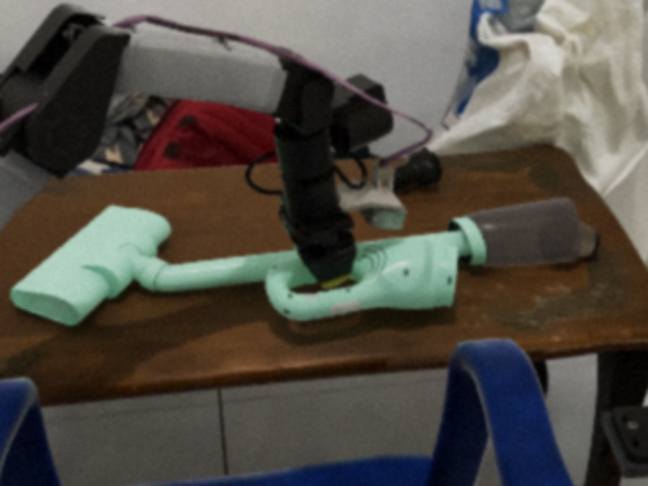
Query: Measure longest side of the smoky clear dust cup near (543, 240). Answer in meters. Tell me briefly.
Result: Approximately 0.14 meters.
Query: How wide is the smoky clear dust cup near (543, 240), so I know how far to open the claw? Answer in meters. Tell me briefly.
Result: 0.07 meters, roughly.
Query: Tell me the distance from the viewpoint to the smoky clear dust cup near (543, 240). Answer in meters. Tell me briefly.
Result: Close to 1.26 meters.
